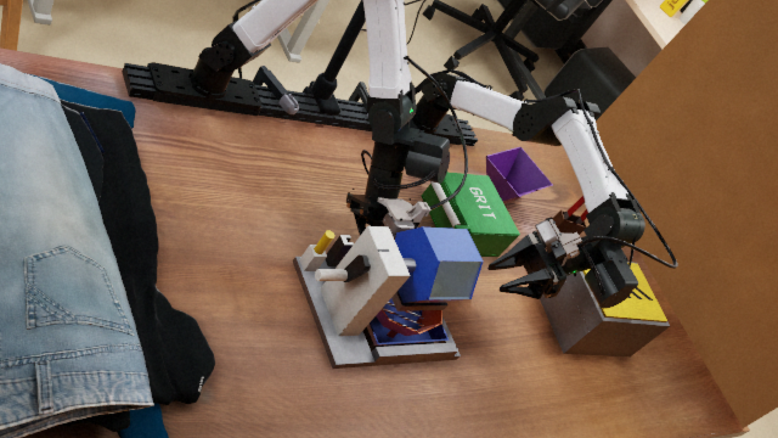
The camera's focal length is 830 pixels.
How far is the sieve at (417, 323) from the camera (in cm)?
140.2
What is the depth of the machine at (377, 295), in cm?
130.4
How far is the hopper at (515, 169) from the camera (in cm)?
179.8
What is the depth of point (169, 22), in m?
2.80
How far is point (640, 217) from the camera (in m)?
1.38
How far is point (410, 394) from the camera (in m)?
1.33
